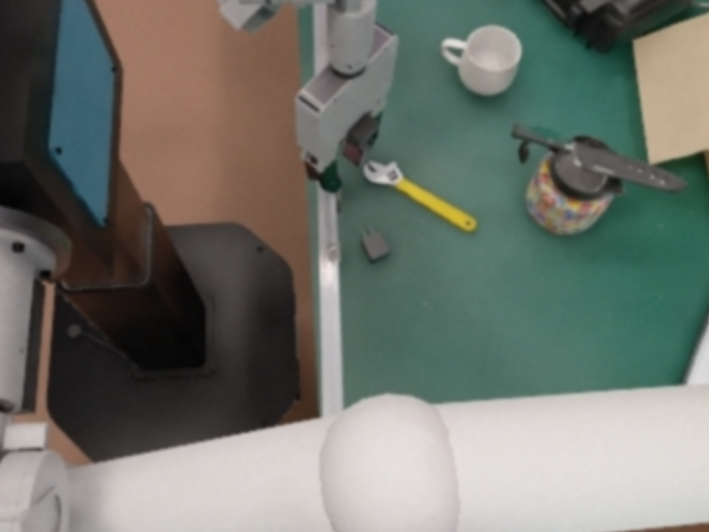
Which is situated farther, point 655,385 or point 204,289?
point 204,289

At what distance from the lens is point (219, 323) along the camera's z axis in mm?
1654

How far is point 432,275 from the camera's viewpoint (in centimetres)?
119.8

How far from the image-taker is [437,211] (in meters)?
1.226

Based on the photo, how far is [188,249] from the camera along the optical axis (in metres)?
1.711

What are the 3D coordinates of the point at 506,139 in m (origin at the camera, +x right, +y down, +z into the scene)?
(0.247, -0.207, 1.284)

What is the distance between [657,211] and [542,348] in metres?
0.300

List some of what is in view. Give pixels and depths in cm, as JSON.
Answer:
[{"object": "yellow adjustable wrench", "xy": [437, 204], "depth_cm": 122.9}, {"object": "white mug", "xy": [497, 51], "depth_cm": 131.5}, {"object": "floral pot", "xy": [560, 197], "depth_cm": 114.0}]

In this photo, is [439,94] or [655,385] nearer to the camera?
[655,385]

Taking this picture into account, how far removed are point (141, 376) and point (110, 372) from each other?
0.070 metres

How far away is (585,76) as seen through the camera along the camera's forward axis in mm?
1331

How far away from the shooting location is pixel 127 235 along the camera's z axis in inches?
40.46

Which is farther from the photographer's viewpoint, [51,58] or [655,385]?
[655,385]

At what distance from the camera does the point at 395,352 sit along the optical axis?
1.154 meters

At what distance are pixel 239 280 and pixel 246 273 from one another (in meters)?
0.022

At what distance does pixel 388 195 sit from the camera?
48.92 inches

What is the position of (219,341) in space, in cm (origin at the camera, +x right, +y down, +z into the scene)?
(-28.6, 16.0, 164.1)

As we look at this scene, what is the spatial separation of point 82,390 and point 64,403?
0.043 m
